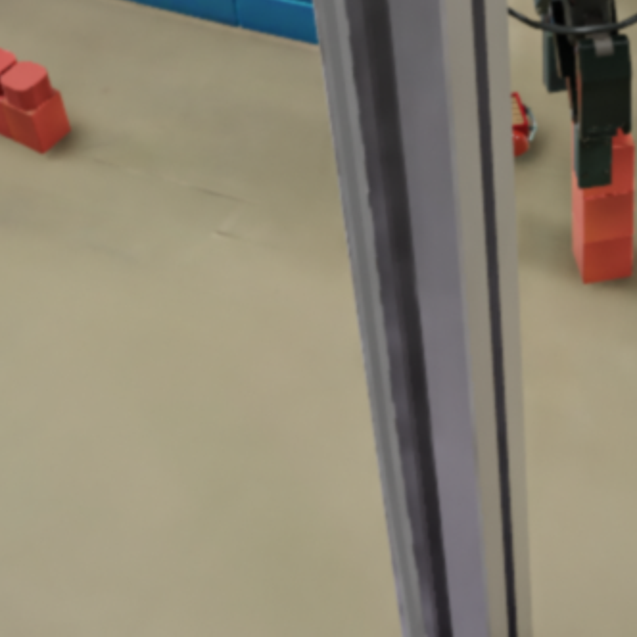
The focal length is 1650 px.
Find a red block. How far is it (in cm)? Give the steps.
Location: (45, 127)
Edges: (19, 63), (47, 150)
Span in pixels = √((47 − 19)² + (150 − 63)²) = 91 px
Actual span ≈ 6.7 cm
Distance = focal length × actual span / span in pixels = 1650 × 6.7 / 91 = 121.5 cm
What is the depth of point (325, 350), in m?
1.046
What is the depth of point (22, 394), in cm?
104.7
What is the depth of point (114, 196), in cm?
117.1
